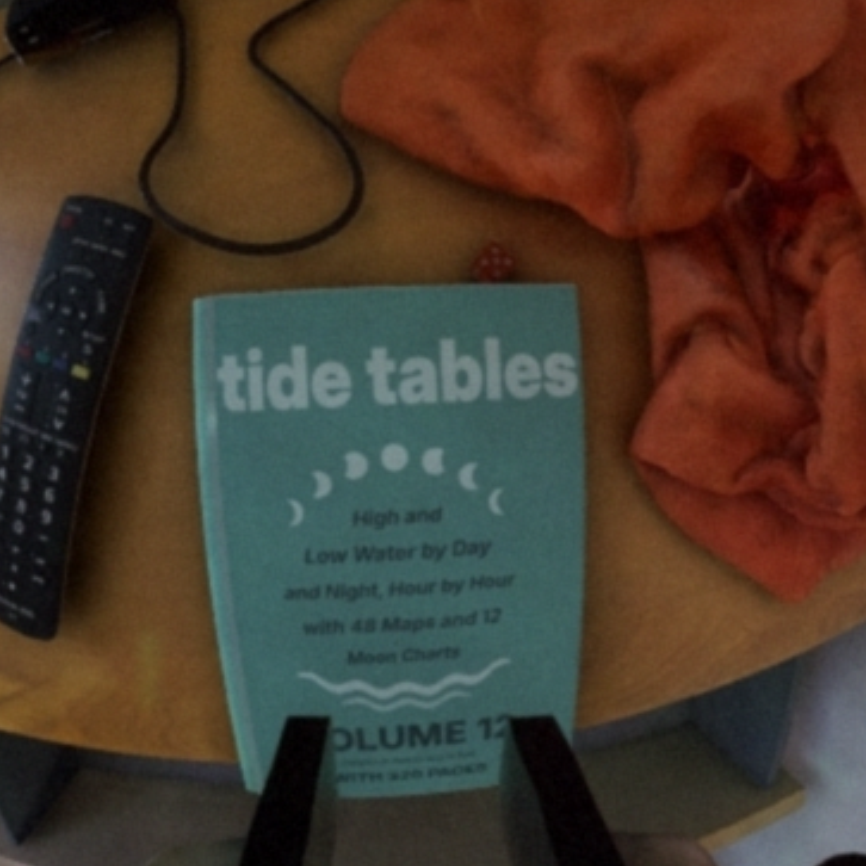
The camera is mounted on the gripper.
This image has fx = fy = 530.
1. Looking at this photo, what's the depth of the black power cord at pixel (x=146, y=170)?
about 205 mm
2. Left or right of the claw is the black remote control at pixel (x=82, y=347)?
left
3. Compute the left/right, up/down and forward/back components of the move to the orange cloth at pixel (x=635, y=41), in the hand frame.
right: 86 mm, up: 184 mm, forward: 94 mm
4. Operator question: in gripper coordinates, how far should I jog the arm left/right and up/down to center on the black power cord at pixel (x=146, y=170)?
left: 115 mm, up: 150 mm
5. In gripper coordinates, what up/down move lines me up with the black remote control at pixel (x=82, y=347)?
up: 70 mm
